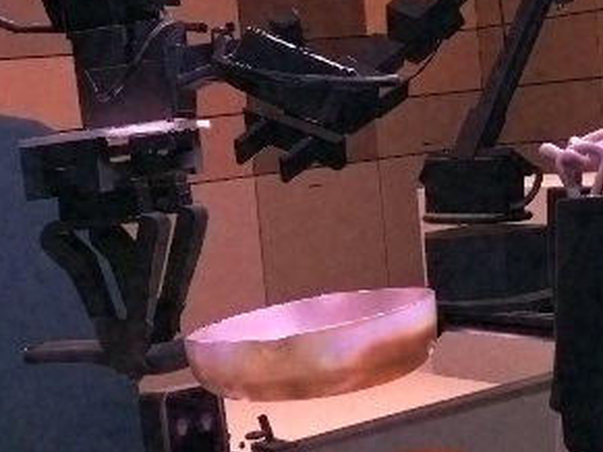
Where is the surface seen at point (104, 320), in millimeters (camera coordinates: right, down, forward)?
(-90, 43, 610)

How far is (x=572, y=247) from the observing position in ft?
1.03

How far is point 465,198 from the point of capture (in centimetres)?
124.3

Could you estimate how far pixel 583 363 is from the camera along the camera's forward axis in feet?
1.02

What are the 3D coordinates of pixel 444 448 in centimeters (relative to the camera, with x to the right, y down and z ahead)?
(8.6, 13.5, 82.1)

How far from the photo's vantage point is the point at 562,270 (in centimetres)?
31.6

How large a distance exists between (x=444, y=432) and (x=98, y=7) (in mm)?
383

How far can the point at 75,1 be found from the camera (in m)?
0.62

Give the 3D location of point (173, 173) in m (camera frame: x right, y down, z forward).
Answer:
(-0.063, -0.026, 0.662)

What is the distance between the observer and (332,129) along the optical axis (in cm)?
112.3

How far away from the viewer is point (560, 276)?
317 millimetres

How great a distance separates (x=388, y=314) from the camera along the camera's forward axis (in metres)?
0.57

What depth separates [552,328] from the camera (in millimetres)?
1148
